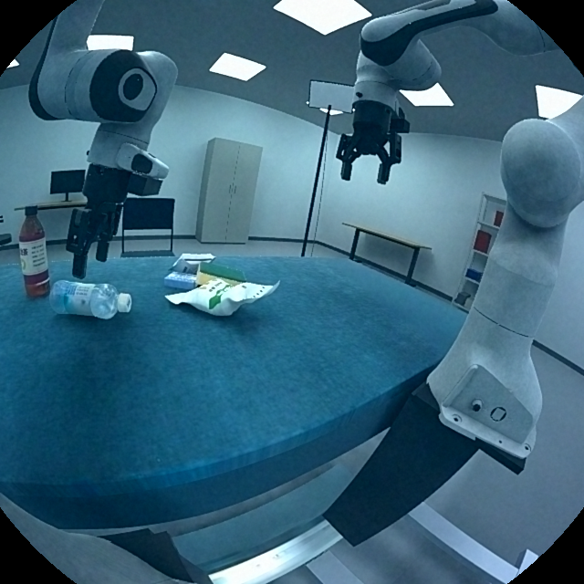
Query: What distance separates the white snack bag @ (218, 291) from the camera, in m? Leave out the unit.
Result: 0.437
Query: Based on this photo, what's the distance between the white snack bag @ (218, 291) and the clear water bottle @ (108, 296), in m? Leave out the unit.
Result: 0.197
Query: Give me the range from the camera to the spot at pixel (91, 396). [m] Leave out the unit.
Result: 0.201
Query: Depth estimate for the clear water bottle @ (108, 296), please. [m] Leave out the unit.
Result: 0.325
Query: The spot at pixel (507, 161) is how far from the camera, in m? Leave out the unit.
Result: 0.161
